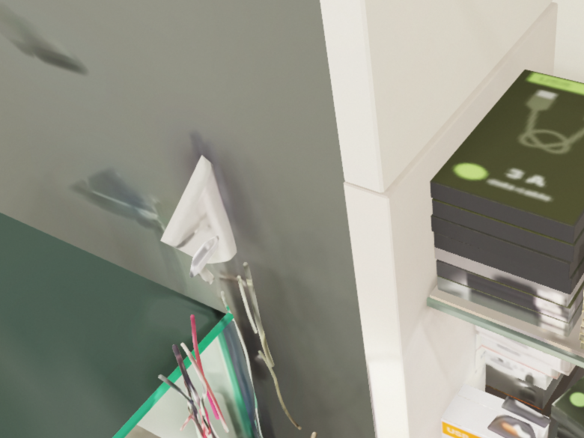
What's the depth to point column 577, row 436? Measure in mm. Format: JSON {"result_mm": 814}
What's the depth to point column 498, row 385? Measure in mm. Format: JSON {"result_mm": 920}
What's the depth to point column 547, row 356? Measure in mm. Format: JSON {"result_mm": 802}
